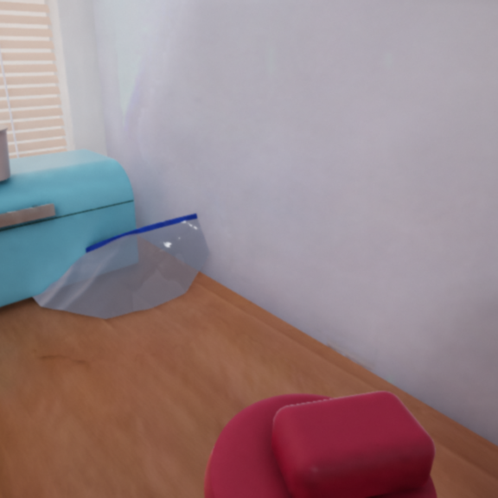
1. The clear zip bag at (104, 288) length?
[a] 10.4 in
[b] 19.3 in
[c] 66.7 in
[d] 35.9 in
a
